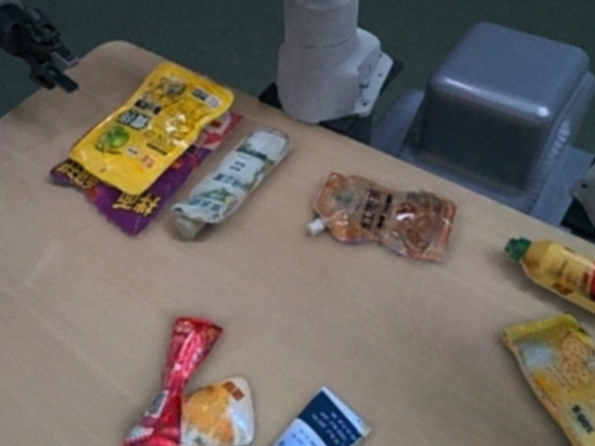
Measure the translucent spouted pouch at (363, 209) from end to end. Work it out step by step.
Physical span ≈ 18.7 cm
Edge pixels: (316, 198), (451, 231)
Span in the image = sqrt((451 - 316)^2 + (231 - 198)^2) = 139 px
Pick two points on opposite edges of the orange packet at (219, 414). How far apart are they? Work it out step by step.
Physical span ≈ 8.4 cm
Edge pixels: (181, 422), (252, 409)
Span in the image = sqrt((252 - 181)^2 + (422 - 409)^2) = 72 px
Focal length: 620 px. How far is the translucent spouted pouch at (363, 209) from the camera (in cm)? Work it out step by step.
Distance = focal length * physical span / span in the image = 620 * 18.7 / 139 = 83.4 cm
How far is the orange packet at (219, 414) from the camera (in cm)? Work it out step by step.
Distance = focal length * physical span / span in the image = 620 * 8.4 / 72 = 72.3 cm
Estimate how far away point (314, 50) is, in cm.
93.4
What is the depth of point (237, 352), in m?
0.775
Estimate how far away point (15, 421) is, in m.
0.752
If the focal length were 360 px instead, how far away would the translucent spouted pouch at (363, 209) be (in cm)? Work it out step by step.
Distance = focal length * physical span / span in the image = 360 * 18.7 / 139 = 48.4 cm
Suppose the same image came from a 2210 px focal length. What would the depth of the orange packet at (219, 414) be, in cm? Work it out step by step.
Distance = focal length * physical span / span in the image = 2210 * 8.4 / 72 = 257.8 cm
